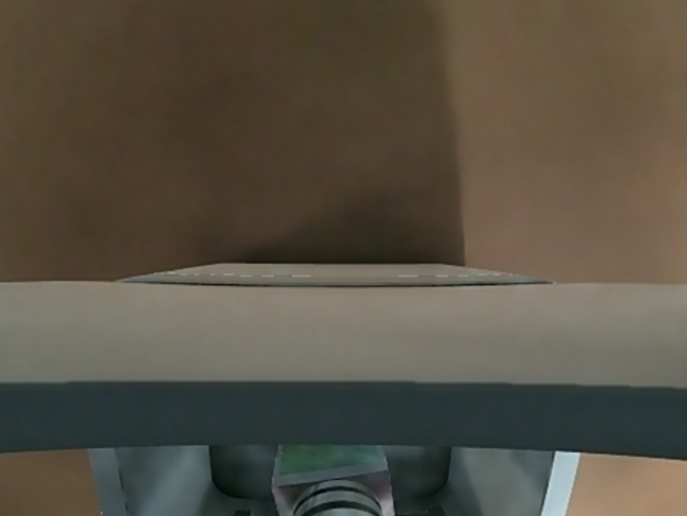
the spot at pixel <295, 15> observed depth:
212 mm
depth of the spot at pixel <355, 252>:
222 mm
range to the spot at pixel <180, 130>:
213 mm
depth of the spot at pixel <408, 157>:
220 mm
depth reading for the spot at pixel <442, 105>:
219 mm
